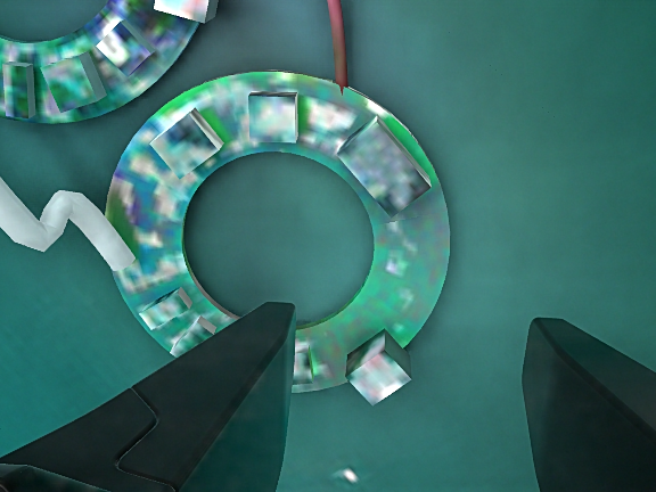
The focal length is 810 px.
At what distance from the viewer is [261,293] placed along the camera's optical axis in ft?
0.472

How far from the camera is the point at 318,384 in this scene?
14.8cm

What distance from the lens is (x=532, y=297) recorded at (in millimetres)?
141

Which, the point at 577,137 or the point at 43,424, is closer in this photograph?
the point at 577,137

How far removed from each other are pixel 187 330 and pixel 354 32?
0.059 m

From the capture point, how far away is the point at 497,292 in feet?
0.462

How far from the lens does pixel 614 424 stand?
0.078 meters

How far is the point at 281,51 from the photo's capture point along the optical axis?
5.02 inches

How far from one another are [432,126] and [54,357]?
3.19 inches

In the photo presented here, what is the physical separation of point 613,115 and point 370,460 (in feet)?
0.256

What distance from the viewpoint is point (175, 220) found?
0.450 feet

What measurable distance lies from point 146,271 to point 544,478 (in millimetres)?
76

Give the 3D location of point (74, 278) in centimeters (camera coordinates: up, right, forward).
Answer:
(-0.6, -4.5, 14.5)

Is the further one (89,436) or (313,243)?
(313,243)

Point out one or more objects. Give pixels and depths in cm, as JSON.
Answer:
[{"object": "green ring board", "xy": [208, 137], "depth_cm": 12.7}]

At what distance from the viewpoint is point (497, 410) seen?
0.150m

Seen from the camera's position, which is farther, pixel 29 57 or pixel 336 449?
pixel 336 449

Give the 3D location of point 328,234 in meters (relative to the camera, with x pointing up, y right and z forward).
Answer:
(0.002, 0.000, 0.139)
